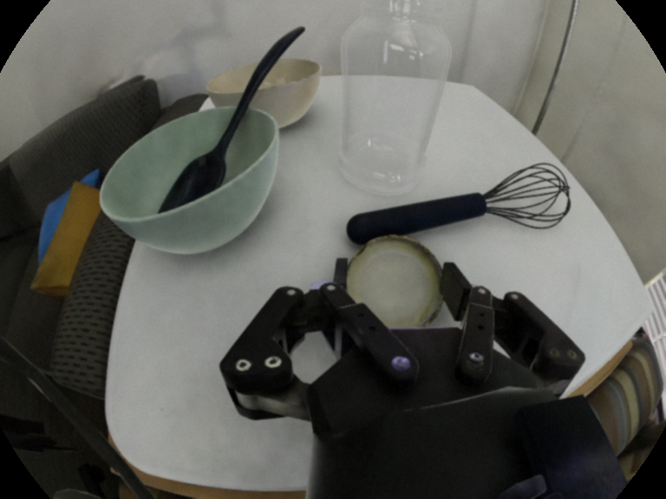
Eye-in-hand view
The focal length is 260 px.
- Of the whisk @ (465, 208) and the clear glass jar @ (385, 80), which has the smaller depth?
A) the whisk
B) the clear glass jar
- B
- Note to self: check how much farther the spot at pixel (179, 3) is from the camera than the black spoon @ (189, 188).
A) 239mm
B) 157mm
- B
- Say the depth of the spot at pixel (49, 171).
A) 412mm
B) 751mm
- A
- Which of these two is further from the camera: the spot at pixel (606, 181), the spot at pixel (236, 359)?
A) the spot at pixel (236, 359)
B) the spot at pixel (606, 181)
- B
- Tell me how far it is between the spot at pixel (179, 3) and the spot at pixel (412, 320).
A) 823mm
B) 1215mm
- A
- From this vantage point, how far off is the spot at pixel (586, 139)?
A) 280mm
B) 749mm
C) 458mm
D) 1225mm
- C
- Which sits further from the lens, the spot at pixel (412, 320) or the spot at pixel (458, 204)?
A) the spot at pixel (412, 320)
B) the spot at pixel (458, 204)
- B
